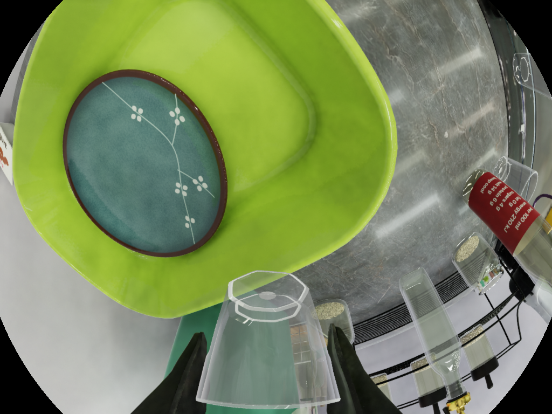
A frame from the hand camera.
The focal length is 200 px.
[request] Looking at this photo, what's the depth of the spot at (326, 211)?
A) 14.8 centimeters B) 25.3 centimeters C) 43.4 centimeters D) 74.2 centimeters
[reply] A
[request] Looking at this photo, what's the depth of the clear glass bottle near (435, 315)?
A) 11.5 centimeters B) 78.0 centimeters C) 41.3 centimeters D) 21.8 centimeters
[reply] D
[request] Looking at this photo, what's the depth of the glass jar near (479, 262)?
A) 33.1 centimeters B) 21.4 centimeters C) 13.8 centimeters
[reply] B
